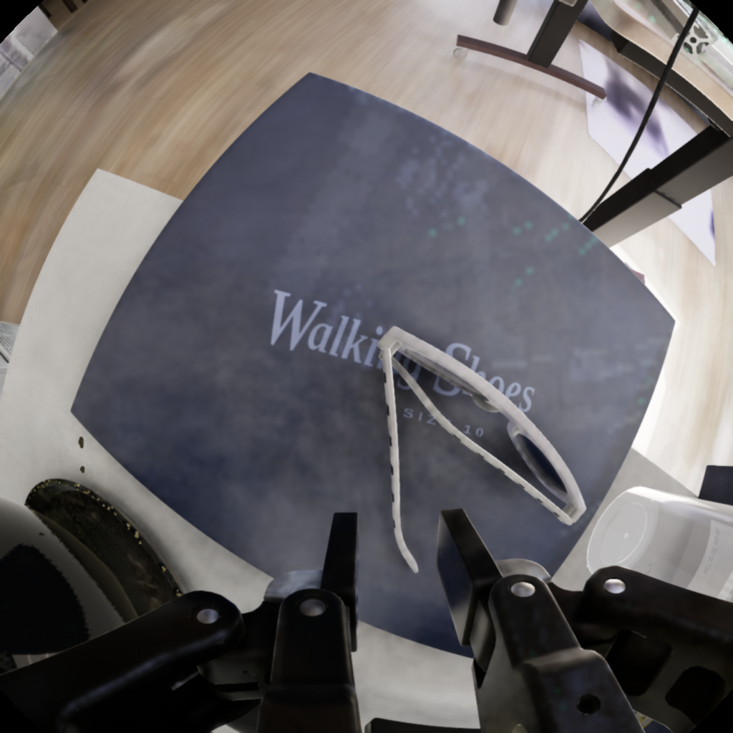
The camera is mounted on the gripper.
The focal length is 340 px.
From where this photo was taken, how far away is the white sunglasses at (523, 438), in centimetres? Around 14.2 centimetres.
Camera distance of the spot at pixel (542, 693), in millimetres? The camera is 22 millimetres from the spot at pixel (542, 693).
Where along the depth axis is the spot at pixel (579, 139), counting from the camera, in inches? The camera is 33.6 inches from the spot at pixel (579, 139).
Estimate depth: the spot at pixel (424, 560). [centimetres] The camera is 15.6 centimetres from the spot at pixel (424, 560).
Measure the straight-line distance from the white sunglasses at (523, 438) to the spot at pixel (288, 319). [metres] Approximately 0.125 metres.
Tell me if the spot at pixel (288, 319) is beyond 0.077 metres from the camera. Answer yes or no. yes
